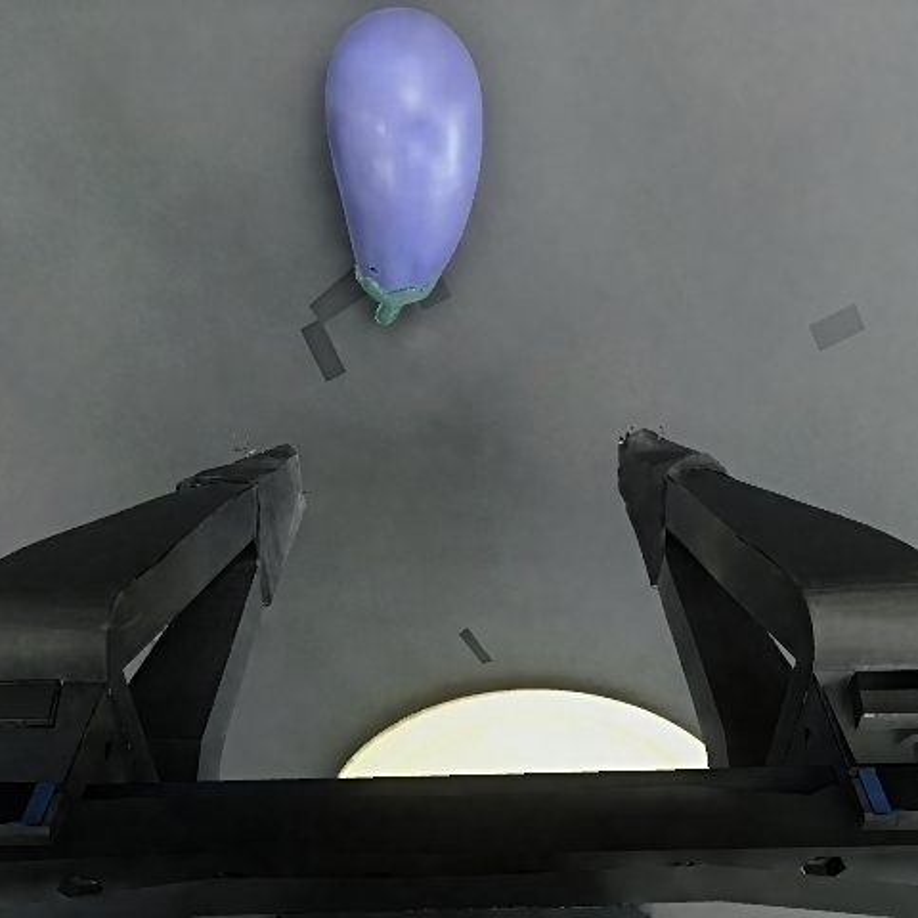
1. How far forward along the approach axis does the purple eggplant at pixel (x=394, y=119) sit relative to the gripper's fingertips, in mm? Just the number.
66
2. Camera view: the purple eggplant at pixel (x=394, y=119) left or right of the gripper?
left
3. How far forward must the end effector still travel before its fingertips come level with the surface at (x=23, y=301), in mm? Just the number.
106
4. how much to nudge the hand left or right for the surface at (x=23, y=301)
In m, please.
left: 0.133
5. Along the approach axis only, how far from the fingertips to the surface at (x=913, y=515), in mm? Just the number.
81
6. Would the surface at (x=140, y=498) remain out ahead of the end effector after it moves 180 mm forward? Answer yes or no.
No
